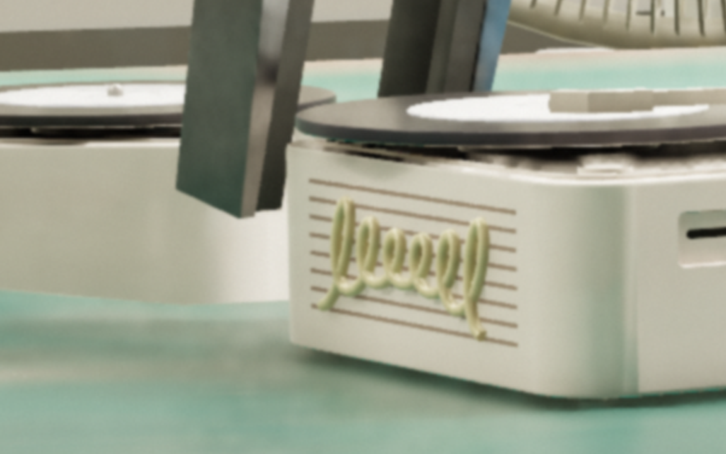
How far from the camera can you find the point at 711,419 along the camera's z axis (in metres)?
1.234

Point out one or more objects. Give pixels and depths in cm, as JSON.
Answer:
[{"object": "white record player", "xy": [692, 282], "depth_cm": 125.7}]

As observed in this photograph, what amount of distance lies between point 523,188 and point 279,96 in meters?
0.113

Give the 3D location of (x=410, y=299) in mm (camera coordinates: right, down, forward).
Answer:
(9, 14, 1301)

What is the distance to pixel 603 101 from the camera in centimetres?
129.2

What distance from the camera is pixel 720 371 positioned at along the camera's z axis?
1261 mm

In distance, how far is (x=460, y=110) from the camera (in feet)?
4.363

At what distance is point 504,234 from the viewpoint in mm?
1266

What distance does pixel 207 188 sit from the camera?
1.367 metres

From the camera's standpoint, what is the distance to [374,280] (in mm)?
1310

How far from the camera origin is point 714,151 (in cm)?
132.1

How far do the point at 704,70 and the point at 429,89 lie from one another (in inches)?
31.83

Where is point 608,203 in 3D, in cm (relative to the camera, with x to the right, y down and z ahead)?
(4.6, -0.4, 124.8)

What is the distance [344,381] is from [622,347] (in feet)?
0.240
